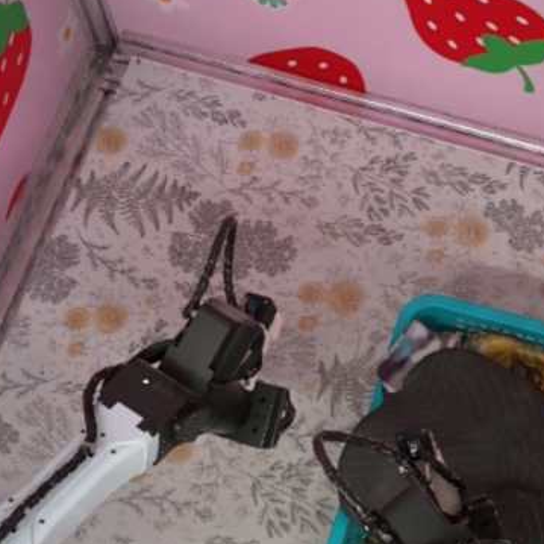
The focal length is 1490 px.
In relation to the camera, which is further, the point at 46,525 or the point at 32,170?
the point at 32,170

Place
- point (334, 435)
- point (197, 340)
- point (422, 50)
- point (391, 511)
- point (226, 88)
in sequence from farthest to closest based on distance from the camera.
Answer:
point (226, 88), point (422, 50), point (197, 340), point (334, 435), point (391, 511)

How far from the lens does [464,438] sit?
58.51 inches

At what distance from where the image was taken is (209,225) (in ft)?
5.92

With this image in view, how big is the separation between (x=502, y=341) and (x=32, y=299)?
56.9cm

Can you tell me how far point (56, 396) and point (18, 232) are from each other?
0.812ft

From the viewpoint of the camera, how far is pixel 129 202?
182.8 cm

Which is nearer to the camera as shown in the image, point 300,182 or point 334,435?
point 334,435

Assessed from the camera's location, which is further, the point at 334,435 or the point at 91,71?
the point at 91,71

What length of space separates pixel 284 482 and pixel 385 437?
0.20 metres

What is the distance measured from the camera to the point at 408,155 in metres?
1.82

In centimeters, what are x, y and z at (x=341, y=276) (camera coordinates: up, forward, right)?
(-0.5, 176.2, 8.3)

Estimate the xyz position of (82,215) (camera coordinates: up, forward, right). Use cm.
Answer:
(6.8, 182.6, -23.0)

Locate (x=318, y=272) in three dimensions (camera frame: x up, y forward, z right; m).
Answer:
(0.000, 1.767, 0.056)

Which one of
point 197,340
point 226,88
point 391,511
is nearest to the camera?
point 391,511

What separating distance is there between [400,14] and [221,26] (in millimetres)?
262

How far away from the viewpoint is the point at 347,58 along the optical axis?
1825mm

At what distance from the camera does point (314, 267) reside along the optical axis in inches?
69.69

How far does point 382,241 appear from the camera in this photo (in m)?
1.77

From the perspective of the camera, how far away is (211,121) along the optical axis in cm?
186.3

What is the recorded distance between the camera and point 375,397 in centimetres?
158.8

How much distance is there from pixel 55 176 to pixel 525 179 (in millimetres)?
586

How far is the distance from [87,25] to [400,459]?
86.3cm
